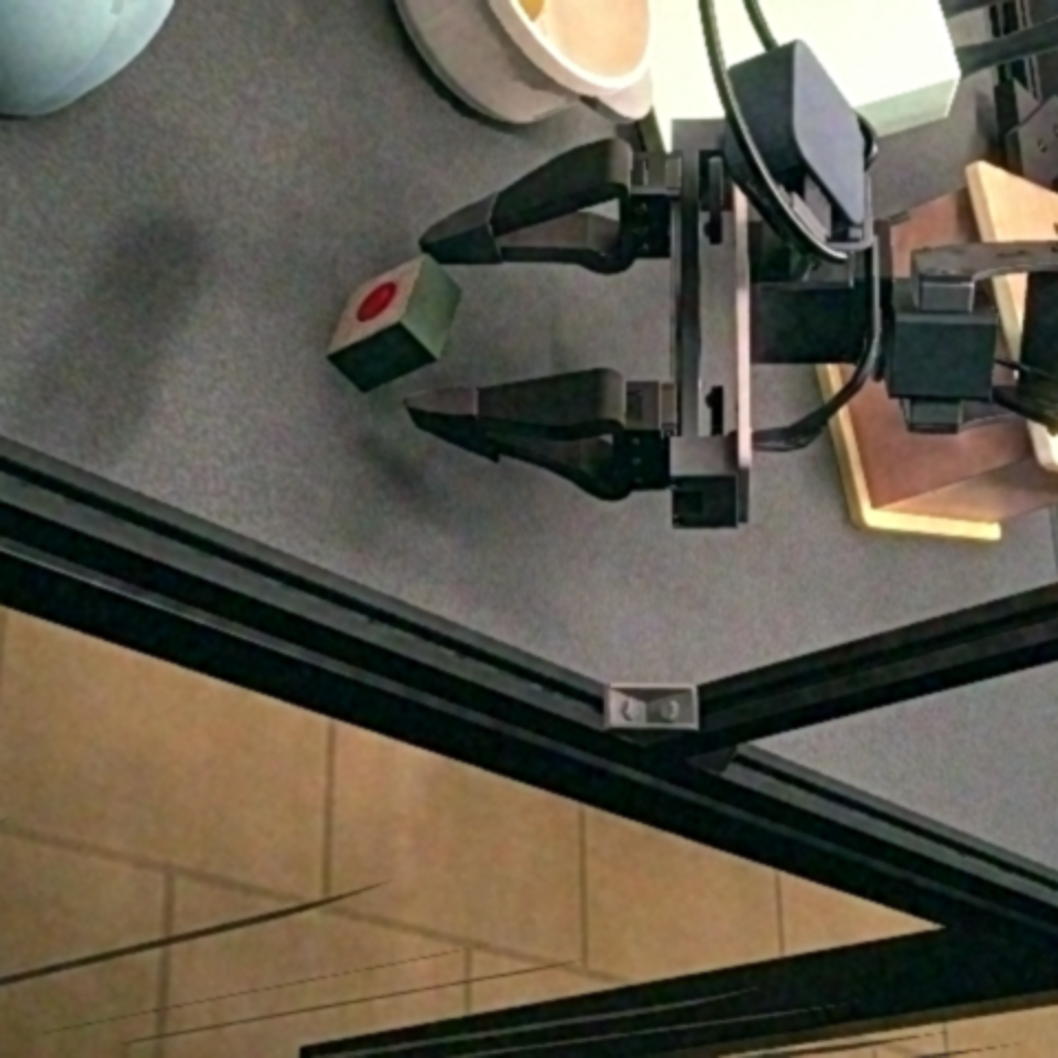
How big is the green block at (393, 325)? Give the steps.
Physical size ≈ 5.4 cm
Opposite edges: (326, 359), (462, 291)
Size in the image = √((462 − 326)² + (359 − 291)²) = 152 px
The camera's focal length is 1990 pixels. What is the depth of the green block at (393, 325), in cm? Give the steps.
Distance = focal length × physical size / size in the image = 1990 × 5.4 / 152 = 70.7 cm
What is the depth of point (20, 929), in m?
1.440
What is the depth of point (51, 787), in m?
1.496
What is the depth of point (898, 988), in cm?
127.4
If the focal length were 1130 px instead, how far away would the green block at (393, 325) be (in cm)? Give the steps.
Distance = focal length × physical size / size in the image = 1130 × 5.4 / 152 = 40.1 cm
